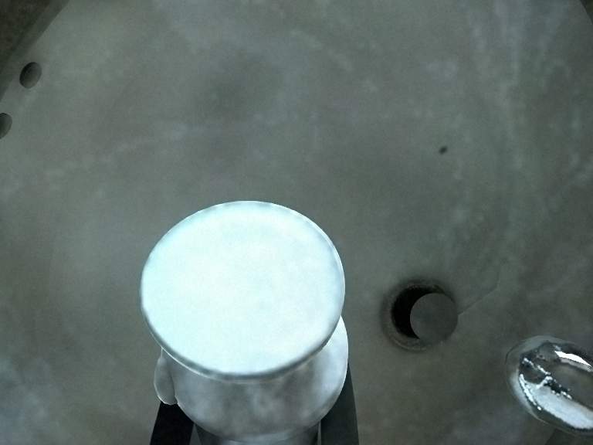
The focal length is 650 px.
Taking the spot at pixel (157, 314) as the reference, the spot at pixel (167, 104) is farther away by 0.327 m.
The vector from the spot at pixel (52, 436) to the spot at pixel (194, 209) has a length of 0.167 m.
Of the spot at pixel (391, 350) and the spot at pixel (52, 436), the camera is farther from the spot at pixel (391, 350).
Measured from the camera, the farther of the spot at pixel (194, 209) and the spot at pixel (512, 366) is the spot at pixel (194, 209).
